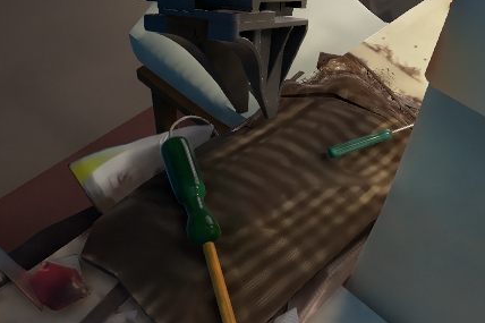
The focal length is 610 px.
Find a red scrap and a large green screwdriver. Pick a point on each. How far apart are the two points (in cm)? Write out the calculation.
Red scrap: at (56, 282), depth ~ 37.5 cm
Large green screwdriver: at (184, 178), depth ~ 41.6 cm
Difference across the image ~ 9.5 cm
Depth difference = 41.6 - 37.5 = 4.1 cm
Distance = sqrt(difference across the image**2 + depth difference**2) = sqrt(9.5**2 + 4.1**2) = 10.3 cm
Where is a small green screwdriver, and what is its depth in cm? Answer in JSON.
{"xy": [386, 133], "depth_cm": 47.9}
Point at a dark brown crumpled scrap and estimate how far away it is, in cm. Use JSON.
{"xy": [345, 87], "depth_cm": 52.3}
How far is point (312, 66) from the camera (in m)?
0.956
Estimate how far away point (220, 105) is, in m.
0.952
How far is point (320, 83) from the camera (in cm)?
53.6
